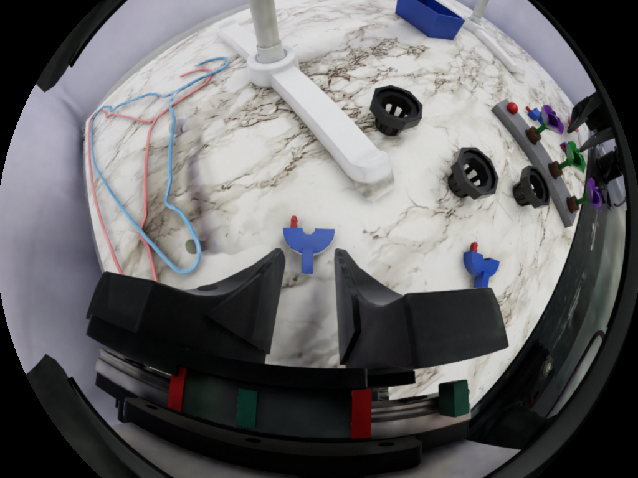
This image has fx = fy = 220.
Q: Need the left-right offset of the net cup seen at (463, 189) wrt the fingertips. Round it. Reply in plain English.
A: 0.13 metres to the right to line up with the net cup seen at (463, 189).
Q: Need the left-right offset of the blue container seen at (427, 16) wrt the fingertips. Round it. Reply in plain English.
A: 0.18 metres to the right to line up with the blue container seen at (427, 16).
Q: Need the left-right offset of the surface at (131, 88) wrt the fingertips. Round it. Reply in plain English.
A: 0.32 metres to the left to line up with the surface at (131, 88).
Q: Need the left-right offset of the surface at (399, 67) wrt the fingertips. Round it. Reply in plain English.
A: 0.10 metres to the right to line up with the surface at (399, 67).
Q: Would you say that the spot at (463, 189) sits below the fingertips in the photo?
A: No.
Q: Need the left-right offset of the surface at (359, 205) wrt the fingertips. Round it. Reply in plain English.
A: 0.04 metres to the right to line up with the surface at (359, 205).
